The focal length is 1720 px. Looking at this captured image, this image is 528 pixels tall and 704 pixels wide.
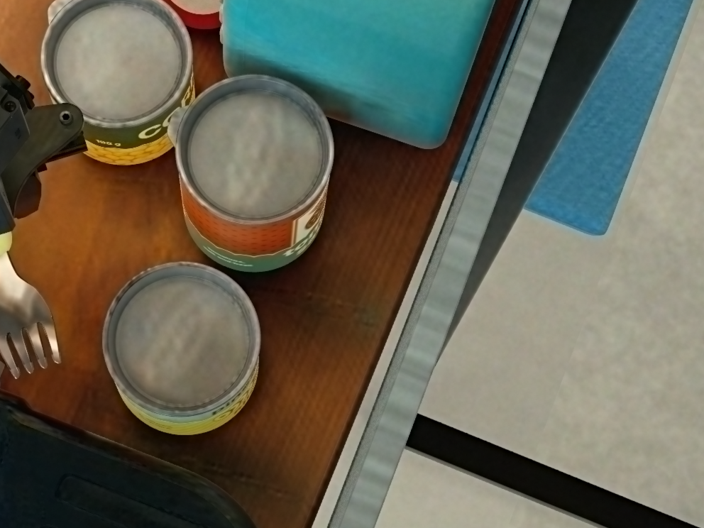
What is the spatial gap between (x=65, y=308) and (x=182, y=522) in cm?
12.4

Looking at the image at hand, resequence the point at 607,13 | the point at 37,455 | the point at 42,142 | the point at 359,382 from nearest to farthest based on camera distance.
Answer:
the point at 607,13
the point at 42,142
the point at 37,455
the point at 359,382

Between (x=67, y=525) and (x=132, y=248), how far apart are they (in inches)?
5.45

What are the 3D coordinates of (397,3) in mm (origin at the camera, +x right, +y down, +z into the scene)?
(18, -102, 671)

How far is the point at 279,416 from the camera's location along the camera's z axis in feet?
2.539

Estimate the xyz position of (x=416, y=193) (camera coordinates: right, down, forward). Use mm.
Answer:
(30, -33, 803)

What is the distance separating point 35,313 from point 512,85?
29.6 centimetres

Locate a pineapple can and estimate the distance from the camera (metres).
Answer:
[188,318], 0.733 metres

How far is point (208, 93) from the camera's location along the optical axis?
72.2 cm

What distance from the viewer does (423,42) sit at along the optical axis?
678 millimetres

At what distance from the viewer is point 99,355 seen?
30.54 inches

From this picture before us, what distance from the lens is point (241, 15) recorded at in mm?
697

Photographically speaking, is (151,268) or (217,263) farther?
(217,263)

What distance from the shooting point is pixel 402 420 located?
1.512 feet

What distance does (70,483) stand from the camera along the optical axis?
2.352ft

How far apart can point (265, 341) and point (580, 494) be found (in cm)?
72.3

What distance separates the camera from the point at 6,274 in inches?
28.26

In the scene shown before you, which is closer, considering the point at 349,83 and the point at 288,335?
the point at 349,83
